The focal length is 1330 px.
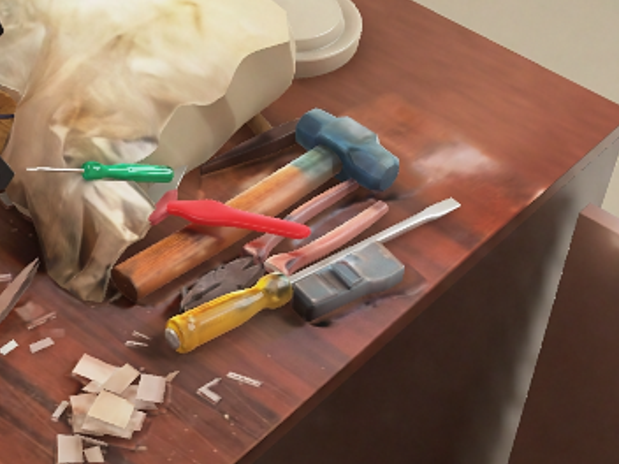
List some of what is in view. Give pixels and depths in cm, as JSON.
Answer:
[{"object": "yellow handled screwdriver", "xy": [248, 299], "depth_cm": 102.5}, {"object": "sledge hammer", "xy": [326, 146], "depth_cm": 116.1}, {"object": "green handled screwdriver", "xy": [120, 171], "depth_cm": 106.7}]

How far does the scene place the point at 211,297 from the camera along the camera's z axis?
1036 mm

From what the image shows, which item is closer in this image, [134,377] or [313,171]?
[134,377]

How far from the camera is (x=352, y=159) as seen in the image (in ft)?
3.761

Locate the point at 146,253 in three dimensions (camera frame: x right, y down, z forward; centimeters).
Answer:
(-12.8, 1.7, 104.9)

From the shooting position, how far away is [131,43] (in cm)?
109.6

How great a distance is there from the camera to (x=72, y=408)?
3.118ft

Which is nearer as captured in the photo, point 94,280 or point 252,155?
point 94,280

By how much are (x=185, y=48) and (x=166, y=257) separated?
18.4 cm

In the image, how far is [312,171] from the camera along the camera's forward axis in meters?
1.137

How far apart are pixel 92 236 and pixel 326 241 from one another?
0.624ft

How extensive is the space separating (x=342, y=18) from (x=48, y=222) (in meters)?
0.397

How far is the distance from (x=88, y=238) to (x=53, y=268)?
37 millimetres

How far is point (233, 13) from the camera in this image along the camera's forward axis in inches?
44.50

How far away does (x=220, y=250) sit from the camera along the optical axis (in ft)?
3.545

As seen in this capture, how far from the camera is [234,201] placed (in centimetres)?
110.3

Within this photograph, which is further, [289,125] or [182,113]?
[289,125]

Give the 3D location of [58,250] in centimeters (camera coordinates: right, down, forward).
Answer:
(-20.0, 1.5, 105.8)
